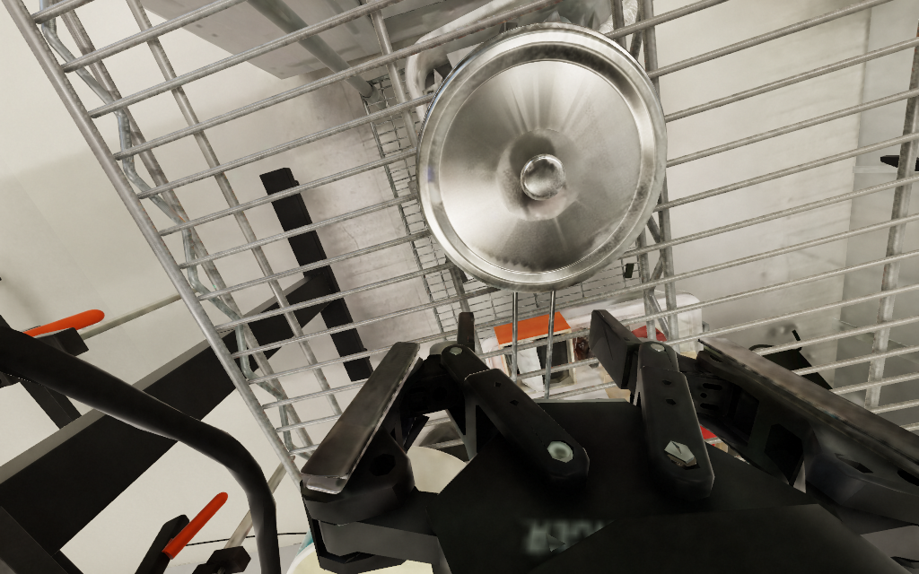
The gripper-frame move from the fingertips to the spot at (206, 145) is 16.6 cm left, 9.0 cm up and 1.7 cm forward.
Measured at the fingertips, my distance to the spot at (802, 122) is 15.5 cm.
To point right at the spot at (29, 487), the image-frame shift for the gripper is down.
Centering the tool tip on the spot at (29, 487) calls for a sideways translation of 41.1 cm left.
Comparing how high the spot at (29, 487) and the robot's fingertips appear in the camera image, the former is lower.
